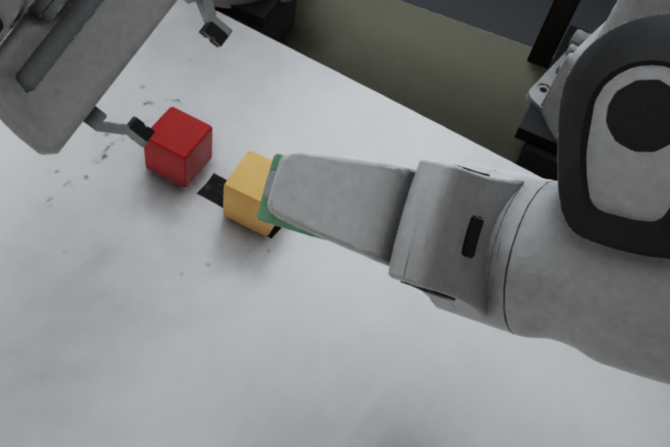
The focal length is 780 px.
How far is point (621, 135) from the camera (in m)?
0.352
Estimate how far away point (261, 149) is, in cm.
76.6
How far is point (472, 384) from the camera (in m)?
0.621
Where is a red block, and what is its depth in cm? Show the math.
Position in the image: (182, 149)
Opposite edges: (163, 177), (194, 117)
Size in pixels = sqrt((194 - 163)^2 + (177 - 117)^2) = 68 px
Real size ≈ 6.5 cm
Depth = focal length * real size / size in pixels = 780 * 6.5 / 68 = 74.6 cm
